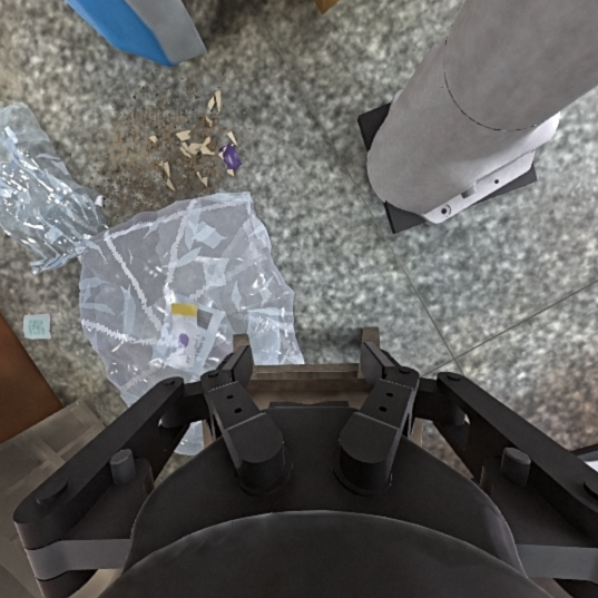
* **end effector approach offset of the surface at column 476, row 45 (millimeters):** 33
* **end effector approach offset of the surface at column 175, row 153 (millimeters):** 210
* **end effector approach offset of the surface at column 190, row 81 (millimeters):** 217
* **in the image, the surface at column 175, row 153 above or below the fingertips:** above
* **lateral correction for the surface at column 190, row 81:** left
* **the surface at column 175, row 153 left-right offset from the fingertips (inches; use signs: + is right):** -8
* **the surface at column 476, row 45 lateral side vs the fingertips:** right
